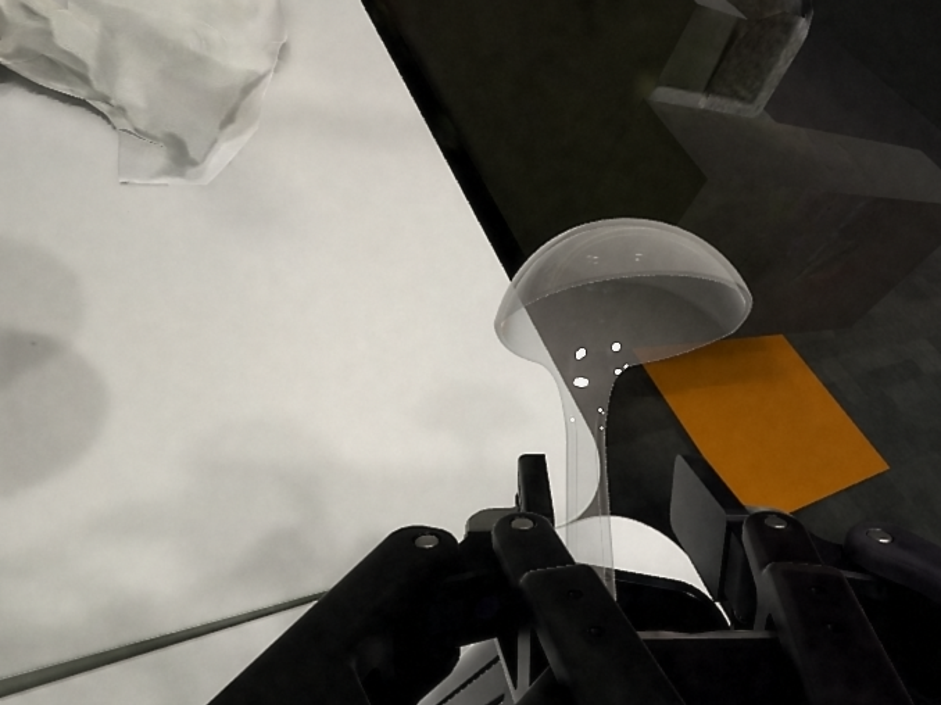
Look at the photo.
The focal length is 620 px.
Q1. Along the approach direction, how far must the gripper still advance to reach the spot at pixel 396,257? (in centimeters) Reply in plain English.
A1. Around 24.1 centimeters to go.

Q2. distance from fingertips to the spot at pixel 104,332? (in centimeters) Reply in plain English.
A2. The spot at pixel 104,332 is 24.5 centimeters away.

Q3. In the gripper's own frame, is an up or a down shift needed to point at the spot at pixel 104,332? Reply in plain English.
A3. In the gripper's frame, pointing straight at the spot at pixel 104,332 requires the gripper to move up.

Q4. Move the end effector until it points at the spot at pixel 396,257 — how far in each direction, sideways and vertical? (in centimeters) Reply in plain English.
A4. Move the gripper 9.2 centimeters left and 4.1 centimeters up.

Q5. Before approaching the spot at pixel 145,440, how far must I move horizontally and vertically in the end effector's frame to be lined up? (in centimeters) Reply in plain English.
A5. Aligning the claw with the spot at pixel 145,440 in the end effector's frame takes 17.6 centimeters left and 2.0 centimeters down.

